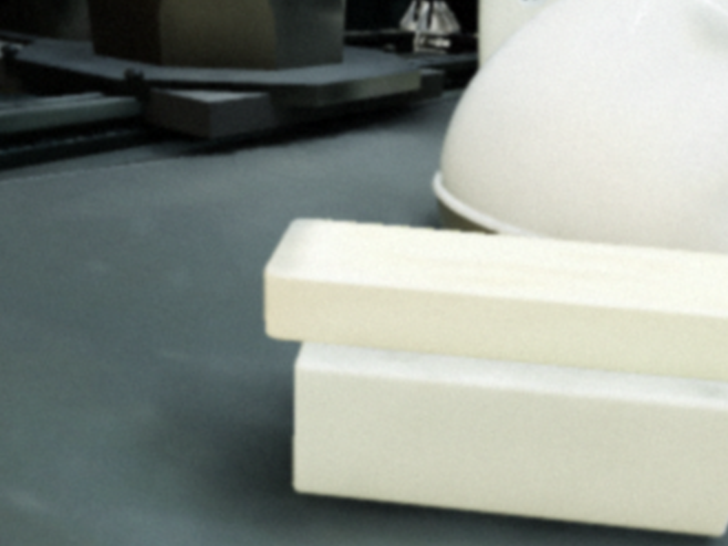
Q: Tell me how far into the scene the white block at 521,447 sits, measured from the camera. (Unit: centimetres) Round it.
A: 9 cm
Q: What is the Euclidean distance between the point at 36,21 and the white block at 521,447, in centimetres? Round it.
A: 43 cm
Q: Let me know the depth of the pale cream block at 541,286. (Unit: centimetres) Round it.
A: 10 cm
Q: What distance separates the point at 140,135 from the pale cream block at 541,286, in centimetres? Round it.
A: 25 cm
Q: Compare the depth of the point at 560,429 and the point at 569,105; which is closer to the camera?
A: the point at 560,429
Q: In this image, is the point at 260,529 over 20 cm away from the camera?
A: no
